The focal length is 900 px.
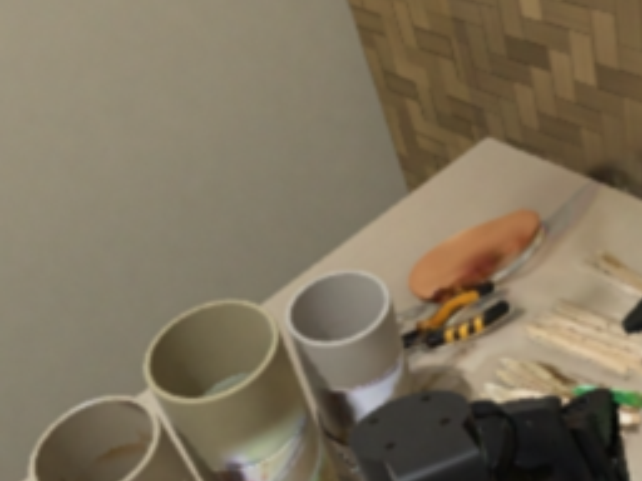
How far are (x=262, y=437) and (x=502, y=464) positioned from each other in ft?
0.728

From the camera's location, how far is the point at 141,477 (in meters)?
0.554

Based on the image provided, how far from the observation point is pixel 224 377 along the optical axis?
68.8 centimetres

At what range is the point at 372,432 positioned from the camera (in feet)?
1.302

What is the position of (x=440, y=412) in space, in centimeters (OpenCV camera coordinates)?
(5.3, 7.6, 39.2)

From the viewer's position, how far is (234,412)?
0.585 m

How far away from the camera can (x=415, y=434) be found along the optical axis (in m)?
0.381

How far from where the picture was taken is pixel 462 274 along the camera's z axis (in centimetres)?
90.0

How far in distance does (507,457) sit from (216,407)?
221mm

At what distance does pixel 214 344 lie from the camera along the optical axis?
669mm

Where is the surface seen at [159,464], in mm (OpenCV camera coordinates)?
(-102, 142, 566)

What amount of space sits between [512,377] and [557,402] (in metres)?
0.345

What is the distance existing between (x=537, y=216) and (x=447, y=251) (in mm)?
108

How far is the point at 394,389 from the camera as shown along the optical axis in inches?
26.89

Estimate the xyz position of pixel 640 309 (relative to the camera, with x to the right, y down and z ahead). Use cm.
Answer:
(18.5, 4.0, 51.0)

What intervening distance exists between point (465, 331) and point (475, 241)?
0.118 m

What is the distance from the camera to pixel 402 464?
0.361 m
